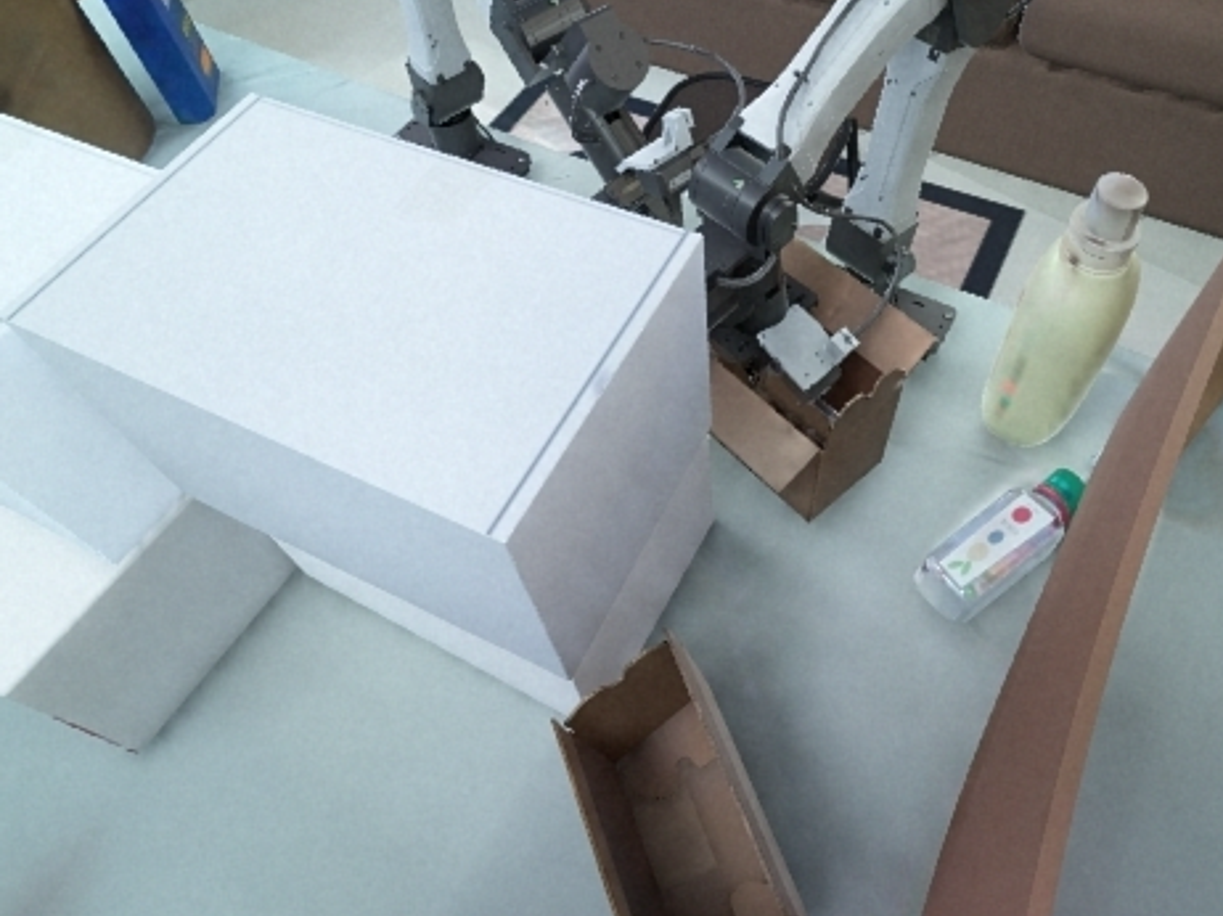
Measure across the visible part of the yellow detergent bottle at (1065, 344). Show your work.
Physical size ≈ 9.4 cm
Opposite edges: (1011, 317), (1103, 363)
Size in pixels = √((1103 - 1011)² + (363 - 317)²) = 103 px
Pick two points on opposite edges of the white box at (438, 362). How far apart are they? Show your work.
Physical size ≈ 40.7 cm
Opposite edges: (119, 206), (680, 480)
Size in pixels = √((680 - 119)² + (480 - 206)²) = 624 px
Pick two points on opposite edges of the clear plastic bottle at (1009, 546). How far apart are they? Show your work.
Physical size ≈ 7.0 cm
Opposite edges: (981, 511), (1029, 571)
Size in pixels = √((1029 - 981)² + (571 - 511)²) = 77 px
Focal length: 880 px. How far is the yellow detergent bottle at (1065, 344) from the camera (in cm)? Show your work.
Distance from the camera = focal length × physical size / size in pixels = 880 × 9.4 / 103 = 80.3 cm
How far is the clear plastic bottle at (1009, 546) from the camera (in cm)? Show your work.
Distance from the camera = focal length × physical size / size in pixels = 880 × 7.0 / 77 = 80.0 cm
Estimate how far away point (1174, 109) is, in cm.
160.1
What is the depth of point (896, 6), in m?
0.66
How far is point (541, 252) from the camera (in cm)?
53.0
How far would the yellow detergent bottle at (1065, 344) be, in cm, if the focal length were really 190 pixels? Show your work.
Distance from the camera = focal length × physical size / size in pixels = 190 × 9.4 / 103 = 17.3 cm
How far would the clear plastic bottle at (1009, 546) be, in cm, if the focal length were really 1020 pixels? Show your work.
Distance from the camera = focal length × physical size / size in pixels = 1020 × 7.0 / 77 = 92.7 cm
